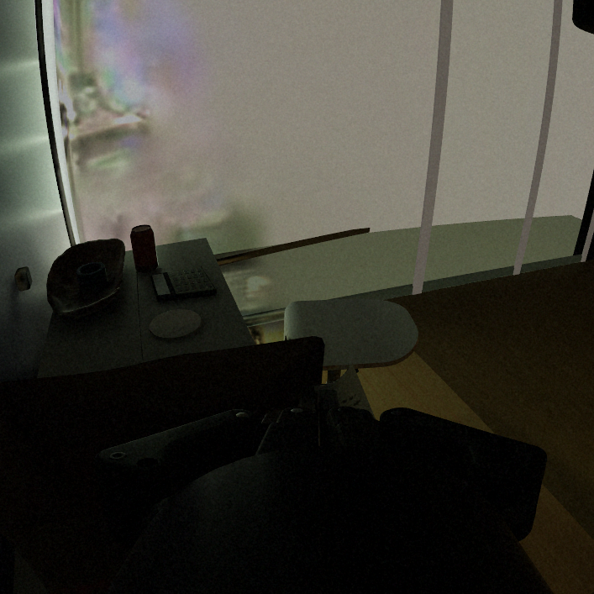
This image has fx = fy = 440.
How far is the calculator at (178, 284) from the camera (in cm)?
110.4
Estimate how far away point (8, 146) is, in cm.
79.0
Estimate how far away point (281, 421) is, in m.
0.141
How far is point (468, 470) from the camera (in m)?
0.114
